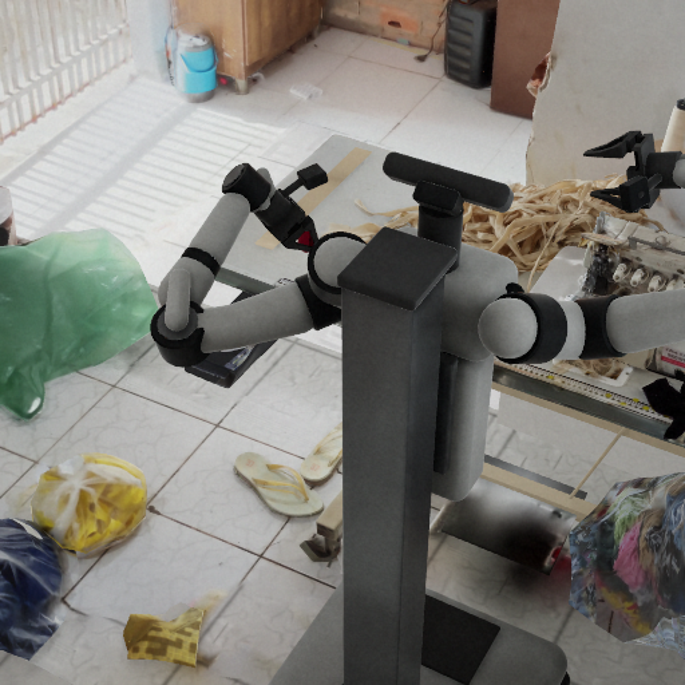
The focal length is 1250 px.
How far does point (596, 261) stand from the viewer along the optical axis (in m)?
2.134

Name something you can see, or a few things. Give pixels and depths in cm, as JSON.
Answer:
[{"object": "flat tan strip", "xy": [353, 161], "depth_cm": 267.5}, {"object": "yellow checked cloth", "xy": [179, 622], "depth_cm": 262.7}, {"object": "black cloth strip", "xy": [674, 407], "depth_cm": 208.0}]

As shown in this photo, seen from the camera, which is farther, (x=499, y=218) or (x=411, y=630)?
(x=499, y=218)

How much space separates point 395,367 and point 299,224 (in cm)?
62.9

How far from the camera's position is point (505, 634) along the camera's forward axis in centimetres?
239.7

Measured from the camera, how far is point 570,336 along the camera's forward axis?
170.3cm

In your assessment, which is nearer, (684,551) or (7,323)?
(684,551)

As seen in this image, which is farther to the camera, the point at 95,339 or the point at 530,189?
the point at 95,339

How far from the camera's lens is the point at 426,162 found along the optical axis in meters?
1.648

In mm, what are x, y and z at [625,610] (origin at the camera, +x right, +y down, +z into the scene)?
(504, 478, 2231)

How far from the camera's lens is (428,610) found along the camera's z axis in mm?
2433

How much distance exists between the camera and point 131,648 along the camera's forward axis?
2.577 metres

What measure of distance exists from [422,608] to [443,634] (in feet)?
1.255

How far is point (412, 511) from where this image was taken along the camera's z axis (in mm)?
1815

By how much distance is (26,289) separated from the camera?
3302mm

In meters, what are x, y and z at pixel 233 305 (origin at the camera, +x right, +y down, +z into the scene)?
(-0.165, -0.056, 1.898)

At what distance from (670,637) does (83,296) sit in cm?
172.8

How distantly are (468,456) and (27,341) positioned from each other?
5.653 feet
